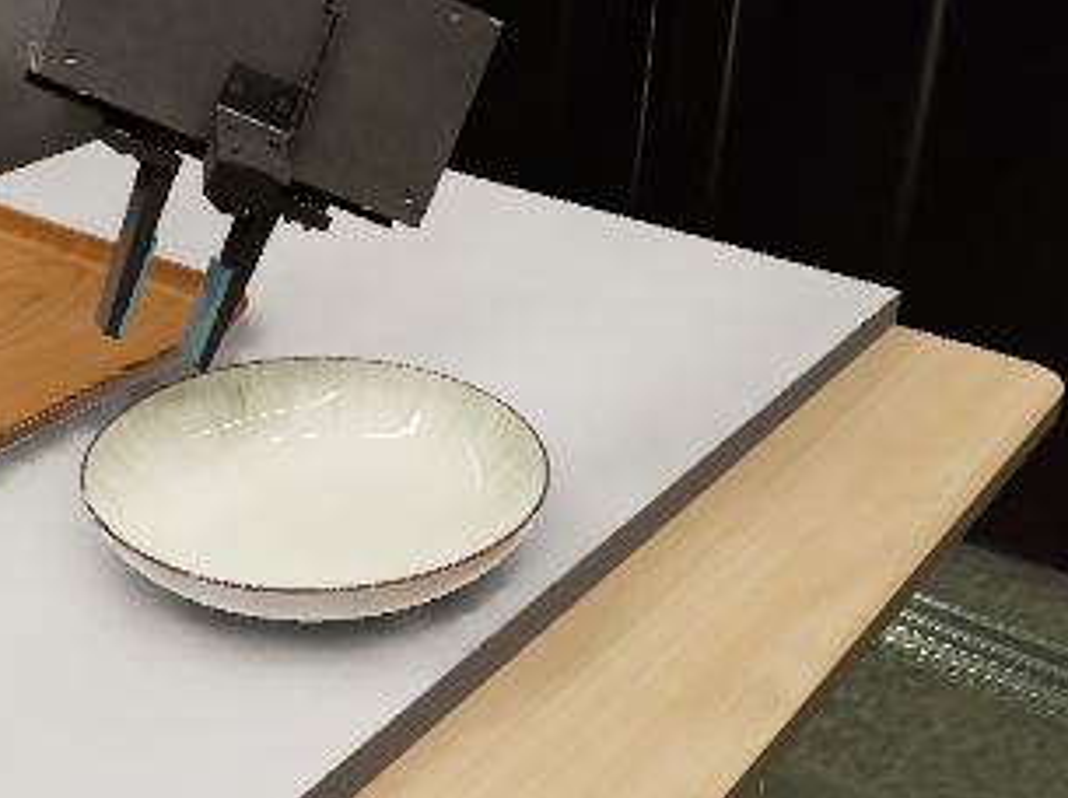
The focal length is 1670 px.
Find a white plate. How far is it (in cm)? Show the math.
Position in the image: (267, 456)
Edge pixels: (81, 488), (549, 488)
Size in pixels = 549 − 81 = 468 px
True size ≈ 18.1 cm
Distance = focal length × true size ÷ size in pixels = 1670 × 18.1 ÷ 468 = 64.6 cm
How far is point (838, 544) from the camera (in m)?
0.71
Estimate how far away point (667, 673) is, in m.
0.63
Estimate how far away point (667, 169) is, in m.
2.07
